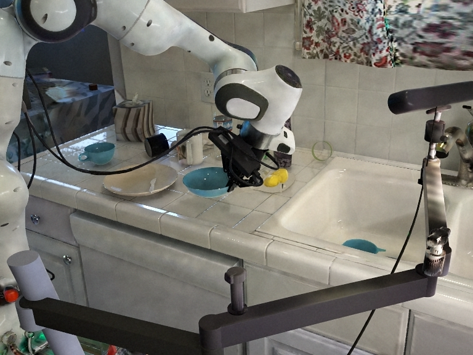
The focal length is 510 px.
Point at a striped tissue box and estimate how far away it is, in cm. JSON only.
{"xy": [134, 116], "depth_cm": 182.5}
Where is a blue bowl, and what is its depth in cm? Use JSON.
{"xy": [201, 180], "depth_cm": 135.8}
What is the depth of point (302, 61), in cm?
162.9
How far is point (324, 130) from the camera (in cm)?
167.8
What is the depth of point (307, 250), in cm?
114.4
